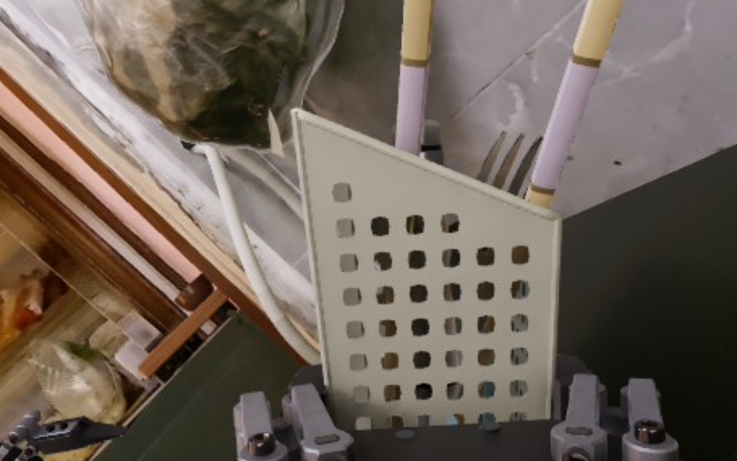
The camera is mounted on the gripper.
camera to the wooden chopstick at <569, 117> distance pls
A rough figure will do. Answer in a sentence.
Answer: Relative to the camera, the wooden chopstick at <569, 117> sits at a depth of 15 centimeters.
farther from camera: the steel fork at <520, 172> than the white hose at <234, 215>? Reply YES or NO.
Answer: NO
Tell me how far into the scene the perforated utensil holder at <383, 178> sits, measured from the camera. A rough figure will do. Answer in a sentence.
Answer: The distance from the camera to the perforated utensil holder at <383, 178> is 17 centimeters.
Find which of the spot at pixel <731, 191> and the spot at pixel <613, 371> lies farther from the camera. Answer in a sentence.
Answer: Between the spot at pixel <613, 371> and the spot at pixel <731, 191>, the one that lies farther from the camera is the spot at pixel <731, 191>.
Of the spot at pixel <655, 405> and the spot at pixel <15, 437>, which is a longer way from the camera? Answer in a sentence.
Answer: In this photo, of the spot at pixel <655, 405> and the spot at pixel <15, 437>, the more distant one is the spot at pixel <15, 437>.
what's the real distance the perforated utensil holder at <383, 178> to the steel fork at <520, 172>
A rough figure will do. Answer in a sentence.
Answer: The actual distance between the perforated utensil holder at <383, 178> and the steel fork at <520, 172> is close to 4 centimeters.
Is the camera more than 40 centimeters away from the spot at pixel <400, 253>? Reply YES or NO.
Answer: NO
